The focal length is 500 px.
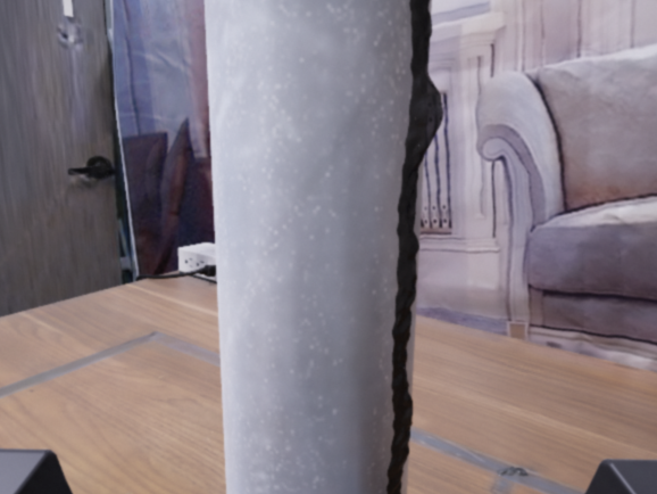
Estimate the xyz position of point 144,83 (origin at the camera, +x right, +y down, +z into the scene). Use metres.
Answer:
(-0.361, -0.321, 0.971)

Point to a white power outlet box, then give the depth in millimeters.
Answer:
[205, 269], 830 millimeters

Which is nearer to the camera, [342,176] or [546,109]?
[342,176]

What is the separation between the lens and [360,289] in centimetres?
9.4

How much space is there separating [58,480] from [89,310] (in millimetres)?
746

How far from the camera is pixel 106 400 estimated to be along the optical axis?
0.484 m

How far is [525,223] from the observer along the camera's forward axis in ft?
2.027

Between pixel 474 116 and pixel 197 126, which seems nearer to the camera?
pixel 474 116

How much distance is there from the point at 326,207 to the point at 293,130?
1.5 centimetres

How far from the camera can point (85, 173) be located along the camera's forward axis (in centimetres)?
185.8

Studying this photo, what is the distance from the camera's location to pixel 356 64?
3.31 inches

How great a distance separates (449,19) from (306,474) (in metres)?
0.631

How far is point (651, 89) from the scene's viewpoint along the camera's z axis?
20.09 inches

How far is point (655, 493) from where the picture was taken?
0.147 feet

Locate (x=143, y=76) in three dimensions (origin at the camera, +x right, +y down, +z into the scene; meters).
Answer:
(-0.363, -0.334, 0.969)

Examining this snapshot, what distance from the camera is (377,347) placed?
0.323 ft

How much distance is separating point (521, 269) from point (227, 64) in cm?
60.0

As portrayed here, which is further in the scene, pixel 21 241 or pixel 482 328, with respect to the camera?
pixel 21 241
